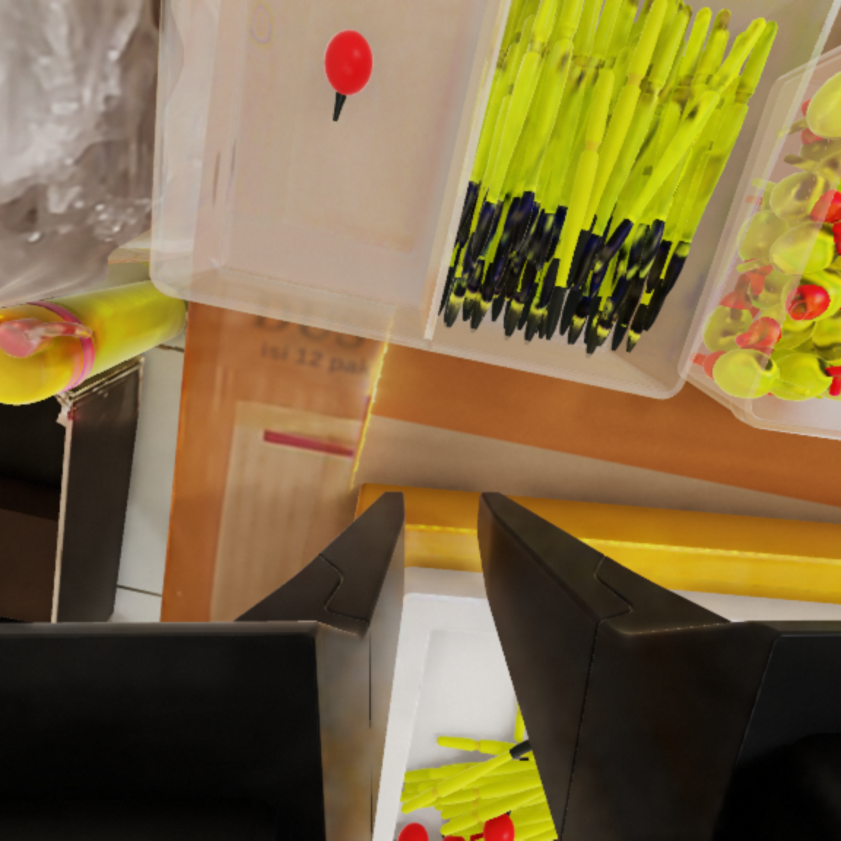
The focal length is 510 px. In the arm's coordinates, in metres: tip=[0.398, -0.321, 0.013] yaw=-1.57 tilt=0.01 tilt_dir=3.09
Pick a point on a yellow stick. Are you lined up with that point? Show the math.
Yellow stick: at (578, 67)
Going straight down, the gripper lands at: (424, 416)
Error right in the image ≈ 0.030 m
Error up in the image ≈ 0.092 m
Image right, in the arm's axes = (cos(yaw), sin(yaw)) = (cos(-1.57), sin(-1.57)) = (0.001, -1.000)
Image up, in the arm's axes = (-sin(yaw), cos(yaw)) = (1.000, 0.001)
Move = error right · image right + error up · image up = 0.030 · (0.001, -1.000) + 0.092 · (1.000, 0.001) = (0.092, -0.030) m
New position = tip + move = (0.398, -0.321) + (0.092, -0.030) = (0.490, -0.351) m
Distance to move = √(0.092² + (-0.030)²) = 0.097 m
Lined up (within 0.02 m)? 0.097 ≥ 0.02, so no
